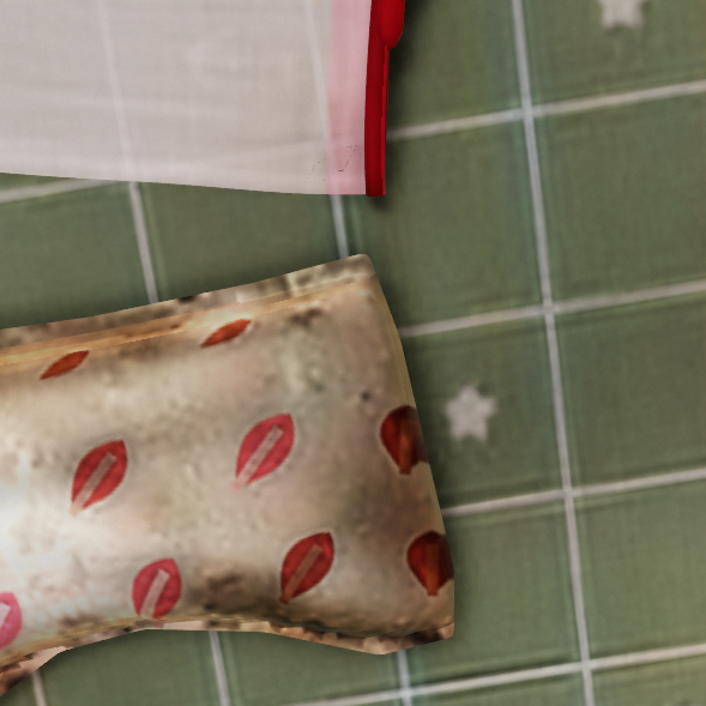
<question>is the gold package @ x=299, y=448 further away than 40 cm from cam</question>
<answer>No.</answer>
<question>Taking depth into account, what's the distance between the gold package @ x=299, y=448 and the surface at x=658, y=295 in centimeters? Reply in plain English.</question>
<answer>Around 10.3 cm.</answer>
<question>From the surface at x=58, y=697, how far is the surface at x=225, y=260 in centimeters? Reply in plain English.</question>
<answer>12.7 cm</answer>
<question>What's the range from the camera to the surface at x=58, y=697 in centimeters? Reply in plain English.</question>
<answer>Around 24.2 cm.</answer>
